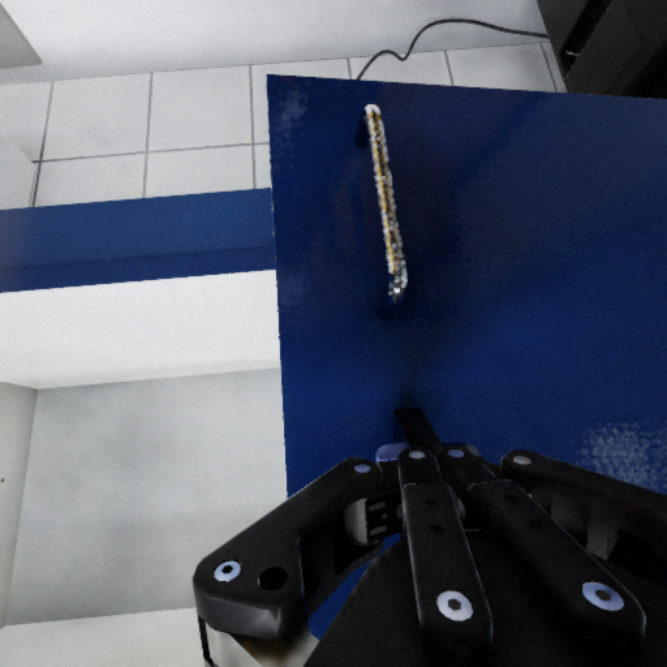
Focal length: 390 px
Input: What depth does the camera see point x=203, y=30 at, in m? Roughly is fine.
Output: around 0.73 meters
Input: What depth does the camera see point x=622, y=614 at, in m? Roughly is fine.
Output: around 0.06 meters
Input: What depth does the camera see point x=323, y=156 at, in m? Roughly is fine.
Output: around 0.21 meters
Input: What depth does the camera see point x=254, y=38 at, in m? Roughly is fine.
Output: around 0.76 meters
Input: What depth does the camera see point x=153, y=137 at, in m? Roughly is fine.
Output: around 0.75 meters
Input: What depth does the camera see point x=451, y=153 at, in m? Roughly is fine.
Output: around 0.23 meters
